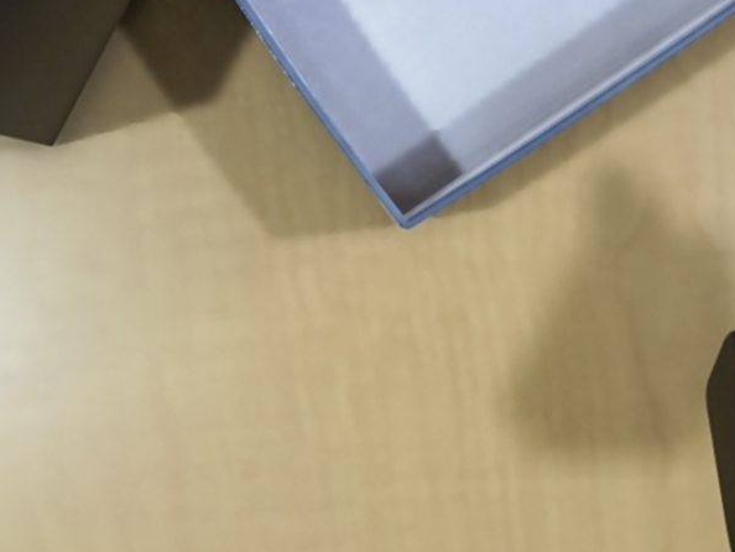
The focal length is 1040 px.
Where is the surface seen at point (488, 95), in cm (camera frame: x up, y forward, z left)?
(5.8, 33.5, -3.9)

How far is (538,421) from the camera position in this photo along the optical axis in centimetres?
34.4

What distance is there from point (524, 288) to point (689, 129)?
0.244 feet

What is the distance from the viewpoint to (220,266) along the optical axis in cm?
34.0

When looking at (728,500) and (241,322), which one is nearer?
(728,500)

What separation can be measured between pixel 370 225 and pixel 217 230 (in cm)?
5.0

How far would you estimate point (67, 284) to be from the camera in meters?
0.34

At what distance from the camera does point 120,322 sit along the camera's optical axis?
1.116 feet

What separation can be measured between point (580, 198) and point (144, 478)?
170 millimetres

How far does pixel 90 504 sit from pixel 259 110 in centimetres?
14.1

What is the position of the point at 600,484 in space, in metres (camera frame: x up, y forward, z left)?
(-0.068, 0.345, -0.076)

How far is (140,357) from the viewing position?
0.34 m

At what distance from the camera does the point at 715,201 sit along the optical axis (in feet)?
1.12

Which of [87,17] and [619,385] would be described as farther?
[619,385]

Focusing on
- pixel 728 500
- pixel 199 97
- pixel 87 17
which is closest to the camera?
pixel 728 500

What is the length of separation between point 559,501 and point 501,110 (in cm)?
12.9

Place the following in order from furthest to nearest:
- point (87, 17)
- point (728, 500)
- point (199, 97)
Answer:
point (199, 97) > point (87, 17) > point (728, 500)

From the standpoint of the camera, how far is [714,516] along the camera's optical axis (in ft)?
1.14

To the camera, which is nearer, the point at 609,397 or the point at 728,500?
the point at 728,500

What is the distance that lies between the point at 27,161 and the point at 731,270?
23.2 centimetres

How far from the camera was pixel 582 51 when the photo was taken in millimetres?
335

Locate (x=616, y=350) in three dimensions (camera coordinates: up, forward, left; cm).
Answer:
(-2.4, 34.3, -8.1)

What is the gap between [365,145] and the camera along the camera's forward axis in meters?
0.34
